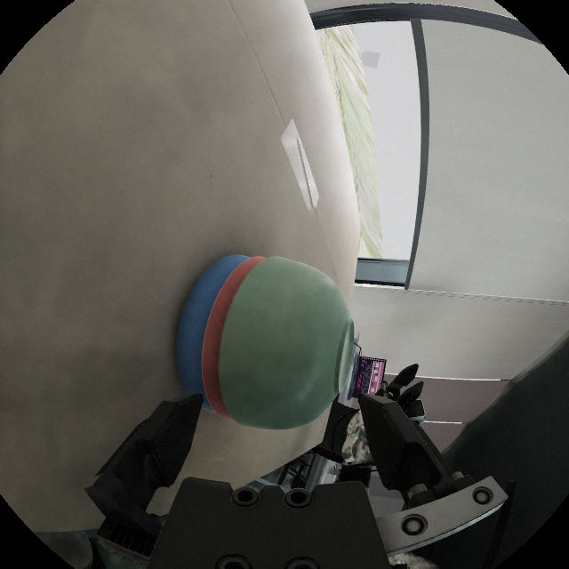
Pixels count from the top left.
Between pixel (x=312, y=316) and the green bowl at (x=278, y=332), the distance is 2.1 cm.
Looking at pixel (x=204, y=162) and the green bowl at (x=278, y=332), what sits nearer the lens is the green bowl at (x=278, y=332).
Of pixel (x=127, y=464) and pixel (x=344, y=428), the more distant from the viewpoint is pixel (x=344, y=428).
Measured point to point, pixel (x=72, y=185) and pixel (x=127, y=464) are 10.9 cm apart.
